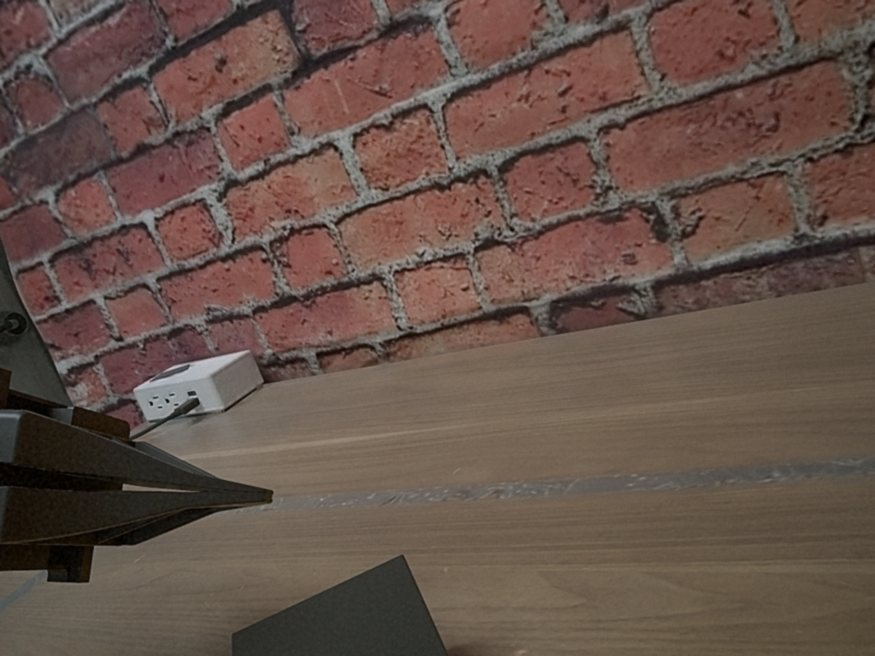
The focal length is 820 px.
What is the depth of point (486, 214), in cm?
75.3
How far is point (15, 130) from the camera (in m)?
0.994
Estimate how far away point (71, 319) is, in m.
1.070
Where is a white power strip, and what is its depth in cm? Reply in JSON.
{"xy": [220, 395], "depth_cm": 90.9}
